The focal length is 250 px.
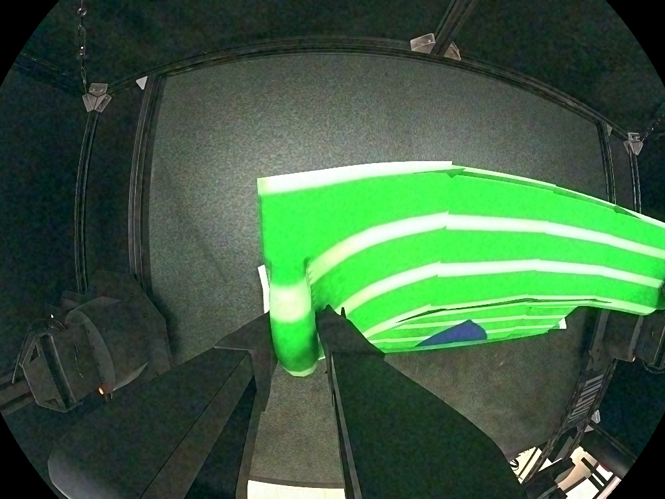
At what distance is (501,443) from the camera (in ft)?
1.107

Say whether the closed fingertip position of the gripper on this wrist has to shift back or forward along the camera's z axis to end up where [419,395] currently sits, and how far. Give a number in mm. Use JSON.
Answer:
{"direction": "back", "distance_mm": 49}

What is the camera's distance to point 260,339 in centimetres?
6.4

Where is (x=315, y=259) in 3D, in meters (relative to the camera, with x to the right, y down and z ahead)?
(-0.005, 0.003, 0.080)

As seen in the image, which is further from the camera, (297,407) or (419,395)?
(297,407)

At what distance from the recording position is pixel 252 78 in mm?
288

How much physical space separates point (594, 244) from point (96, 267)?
2.115ft

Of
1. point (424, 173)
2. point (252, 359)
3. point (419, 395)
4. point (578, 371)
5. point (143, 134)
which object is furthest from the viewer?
point (578, 371)

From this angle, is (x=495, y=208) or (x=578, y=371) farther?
(x=578, y=371)

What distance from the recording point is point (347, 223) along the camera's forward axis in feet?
0.292

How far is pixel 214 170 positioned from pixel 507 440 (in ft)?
2.381

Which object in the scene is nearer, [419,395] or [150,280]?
[419,395]

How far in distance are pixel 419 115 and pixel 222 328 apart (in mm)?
391

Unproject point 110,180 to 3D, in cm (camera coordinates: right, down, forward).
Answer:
(-37.1, -11.5, 30.1)

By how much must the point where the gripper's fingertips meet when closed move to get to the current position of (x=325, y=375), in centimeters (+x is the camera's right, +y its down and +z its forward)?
(0.2, 15.0, 23.3)

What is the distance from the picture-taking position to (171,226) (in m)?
0.306

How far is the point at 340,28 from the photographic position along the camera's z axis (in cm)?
25.4

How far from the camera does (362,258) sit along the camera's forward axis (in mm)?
100

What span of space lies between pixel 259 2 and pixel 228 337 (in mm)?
345

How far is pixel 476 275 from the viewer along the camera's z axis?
127 mm

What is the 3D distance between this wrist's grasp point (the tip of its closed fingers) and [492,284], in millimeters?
116

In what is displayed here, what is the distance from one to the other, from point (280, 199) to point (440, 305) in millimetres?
105

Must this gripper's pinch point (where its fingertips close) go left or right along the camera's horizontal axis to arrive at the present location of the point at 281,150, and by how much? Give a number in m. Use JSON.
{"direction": "left", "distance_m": 0.052}

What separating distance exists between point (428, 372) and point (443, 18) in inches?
18.75

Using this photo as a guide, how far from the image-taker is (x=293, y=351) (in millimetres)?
66

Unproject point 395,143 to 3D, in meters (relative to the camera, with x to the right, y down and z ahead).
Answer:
(0.079, -0.133, 0.295)

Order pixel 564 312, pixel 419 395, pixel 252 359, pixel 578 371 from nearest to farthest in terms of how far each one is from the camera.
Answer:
pixel 419 395 → pixel 252 359 → pixel 564 312 → pixel 578 371
